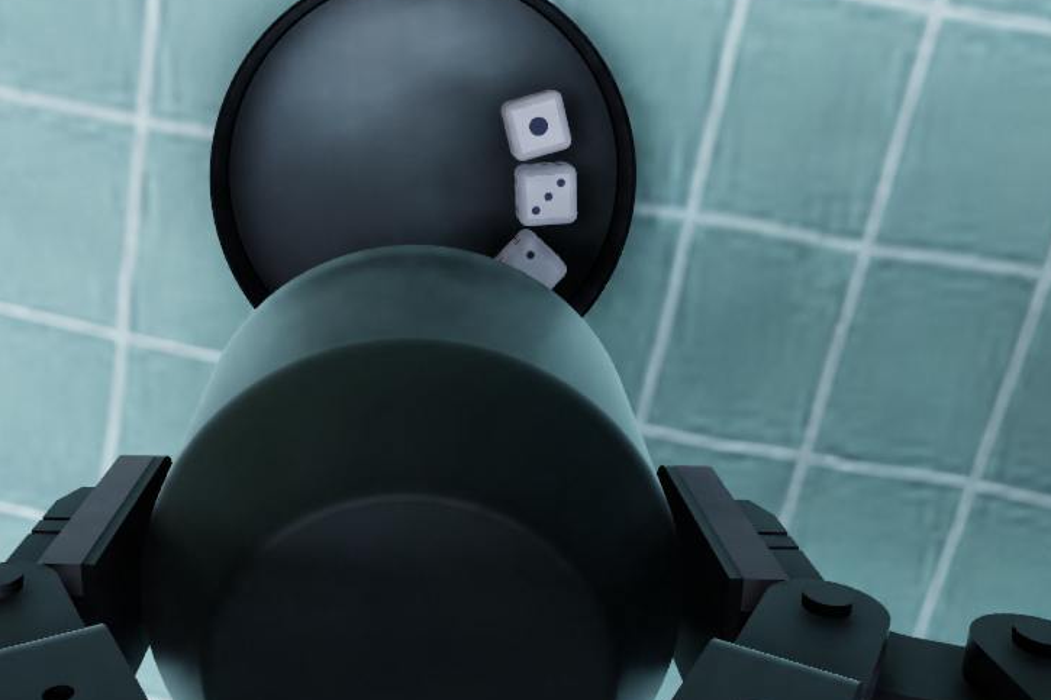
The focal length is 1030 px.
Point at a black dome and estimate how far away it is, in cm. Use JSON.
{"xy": [393, 567], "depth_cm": 11.0}
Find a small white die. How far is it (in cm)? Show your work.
Position in the image: (553, 196)
Edge pixels: (544, 162), (548, 224)
Size in pixels = sqrt((548 - 544)**2 + (224 - 162)**2) = 62 px
Actual size ~ 1.2 cm
Distance = focal length * actual size / size in pixels = 1030 * 1.2 / 62 = 19.9 cm
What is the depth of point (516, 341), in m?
0.129
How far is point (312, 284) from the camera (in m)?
0.158
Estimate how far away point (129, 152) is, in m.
0.216
